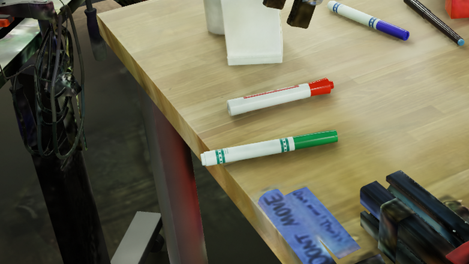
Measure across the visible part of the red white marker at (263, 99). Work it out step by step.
Physical size ~ 9.5 cm
Edges: (227, 108), (310, 88)
Size in the image = sqrt((310 - 227)**2 + (108 - 88)**2) = 85 px
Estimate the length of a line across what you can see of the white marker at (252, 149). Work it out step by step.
Physical size ~ 9.4 cm
Edges: (201, 159), (294, 142)
Size in the image = sqrt((294 - 201)**2 + (159 - 142)**2) = 95 px
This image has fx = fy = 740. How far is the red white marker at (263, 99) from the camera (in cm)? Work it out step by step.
Distance = focal length * physical size / size in the image = 740 * 9.5 / 85 = 82.7 cm
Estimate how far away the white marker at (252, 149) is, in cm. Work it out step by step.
Distance = focal length * physical size / size in the image = 740 * 9.4 / 95 = 73.2 cm
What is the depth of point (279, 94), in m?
0.81
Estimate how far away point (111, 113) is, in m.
2.26
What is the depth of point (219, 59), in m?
0.92
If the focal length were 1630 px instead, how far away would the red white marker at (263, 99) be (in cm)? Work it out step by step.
Distance = focal length * physical size / size in the image = 1630 * 9.5 / 85 = 182.2 cm
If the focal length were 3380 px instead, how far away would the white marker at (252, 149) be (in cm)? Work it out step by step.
Distance = focal length * physical size / size in the image = 3380 * 9.4 / 95 = 334.4 cm
